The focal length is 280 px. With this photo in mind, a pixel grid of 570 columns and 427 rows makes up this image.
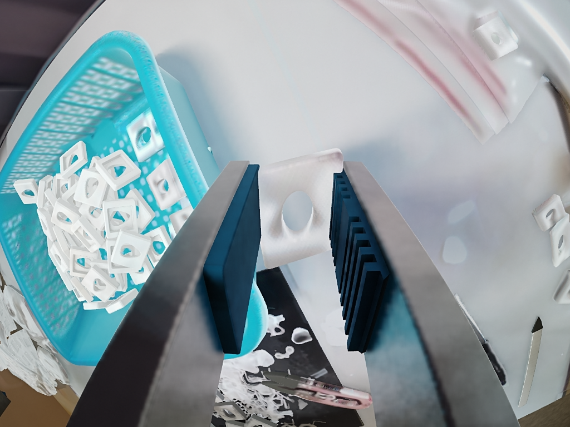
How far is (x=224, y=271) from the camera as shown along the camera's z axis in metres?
0.039

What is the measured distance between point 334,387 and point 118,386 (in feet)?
0.834

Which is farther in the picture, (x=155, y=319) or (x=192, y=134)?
(x=192, y=134)

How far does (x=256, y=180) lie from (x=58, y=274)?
1.070 feet

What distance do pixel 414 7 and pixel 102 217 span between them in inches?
10.76

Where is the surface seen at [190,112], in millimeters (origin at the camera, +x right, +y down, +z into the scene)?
(-65, -69, 178)

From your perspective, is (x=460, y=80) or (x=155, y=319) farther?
(x=460, y=80)

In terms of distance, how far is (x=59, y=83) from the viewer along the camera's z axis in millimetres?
133

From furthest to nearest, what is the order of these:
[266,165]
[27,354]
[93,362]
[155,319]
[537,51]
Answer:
[27,354], [93,362], [537,51], [266,165], [155,319]

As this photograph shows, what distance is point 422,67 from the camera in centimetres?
14.8

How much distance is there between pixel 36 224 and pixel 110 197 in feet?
0.520

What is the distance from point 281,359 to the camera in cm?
22.8

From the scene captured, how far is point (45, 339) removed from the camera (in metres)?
0.343

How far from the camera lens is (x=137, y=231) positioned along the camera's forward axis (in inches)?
8.21

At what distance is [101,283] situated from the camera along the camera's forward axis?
0.722 feet

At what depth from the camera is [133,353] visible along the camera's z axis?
0.079ft

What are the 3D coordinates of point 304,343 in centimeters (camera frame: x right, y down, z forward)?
(1.6, 10.8, 21.8)
